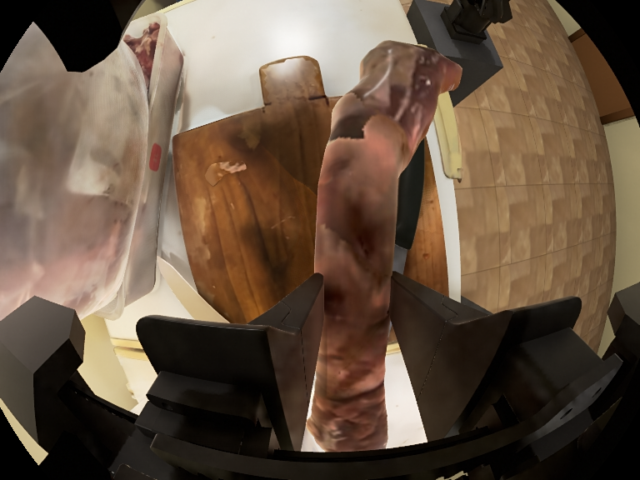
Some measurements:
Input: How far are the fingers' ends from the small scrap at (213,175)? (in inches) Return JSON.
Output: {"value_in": 8.6}
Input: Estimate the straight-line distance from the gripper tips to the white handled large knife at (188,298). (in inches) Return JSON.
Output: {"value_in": 9.5}
